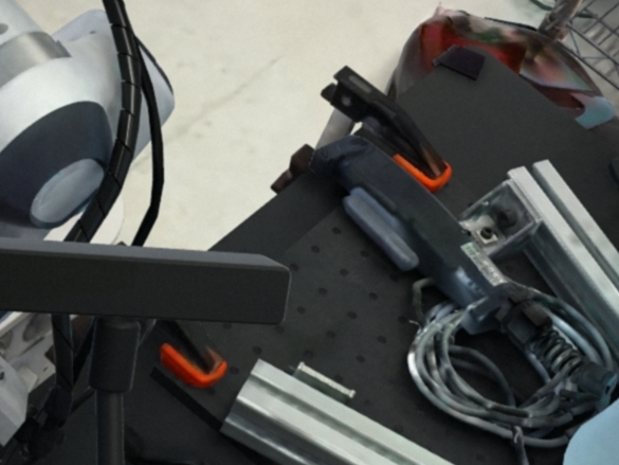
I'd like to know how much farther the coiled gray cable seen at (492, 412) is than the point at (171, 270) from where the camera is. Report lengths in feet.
1.4 ft
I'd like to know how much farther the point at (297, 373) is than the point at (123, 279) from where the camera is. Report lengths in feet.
1.3 ft
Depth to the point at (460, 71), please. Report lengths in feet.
6.3 ft
